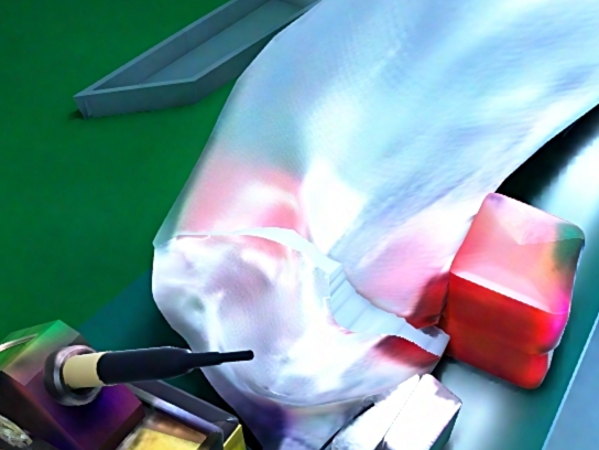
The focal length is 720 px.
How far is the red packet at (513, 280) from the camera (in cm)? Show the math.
Physical size: about 14.9 cm
Opposite edges: (479, 368), (542, 210)
Size in pixels = sqrt((542 - 479)^2 + (368 - 210)^2) = 170 px
Depth = focal length * physical size / size in pixels = 720 * 14.9 / 170 = 63.1 cm
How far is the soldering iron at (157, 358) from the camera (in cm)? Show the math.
Physical size: about 1.5 cm
Opposite edges: (156, 347), (160, 380)
Size in pixels = sqrt((160 - 156)^2 + (380 - 347)^2) = 33 px
Depth = focal length * physical size / size in pixels = 720 * 1.5 / 33 = 32.7 cm
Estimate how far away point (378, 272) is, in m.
0.521
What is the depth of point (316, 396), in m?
0.466
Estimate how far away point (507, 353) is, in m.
0.594
